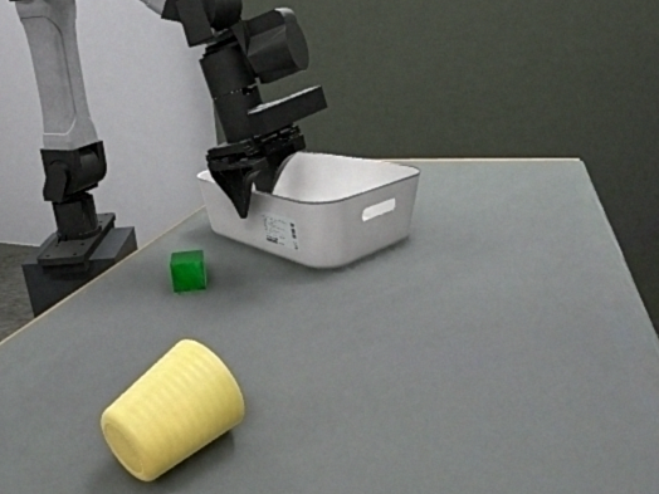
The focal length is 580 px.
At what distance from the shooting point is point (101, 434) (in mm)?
433

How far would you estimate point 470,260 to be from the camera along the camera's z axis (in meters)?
0.742

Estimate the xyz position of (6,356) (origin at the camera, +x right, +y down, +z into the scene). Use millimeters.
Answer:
(-331, 113, 541)

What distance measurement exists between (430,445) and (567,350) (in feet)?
0.614

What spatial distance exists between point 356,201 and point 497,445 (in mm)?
346

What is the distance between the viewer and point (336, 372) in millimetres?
516

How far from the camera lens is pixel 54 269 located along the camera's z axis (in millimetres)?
766

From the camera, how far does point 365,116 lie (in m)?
2.079

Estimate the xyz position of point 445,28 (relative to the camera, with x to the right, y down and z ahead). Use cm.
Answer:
(34.5, -68.5, 191.4)

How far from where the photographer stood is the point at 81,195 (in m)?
0.812

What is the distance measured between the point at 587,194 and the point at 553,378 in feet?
1.774

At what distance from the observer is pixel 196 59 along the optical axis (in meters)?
2.299

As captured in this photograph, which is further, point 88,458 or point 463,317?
point 463,317

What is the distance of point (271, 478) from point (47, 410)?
0.697ft

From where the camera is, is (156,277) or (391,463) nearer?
(391,463)

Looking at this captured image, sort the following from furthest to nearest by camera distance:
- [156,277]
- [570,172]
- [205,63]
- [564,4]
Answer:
[564,4]
[570,172]
[156,277]
[205,63]

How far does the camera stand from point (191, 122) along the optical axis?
2407mm

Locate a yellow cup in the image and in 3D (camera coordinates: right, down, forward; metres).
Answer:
[143, 435], at (-0.123, 0.124, 0.361)
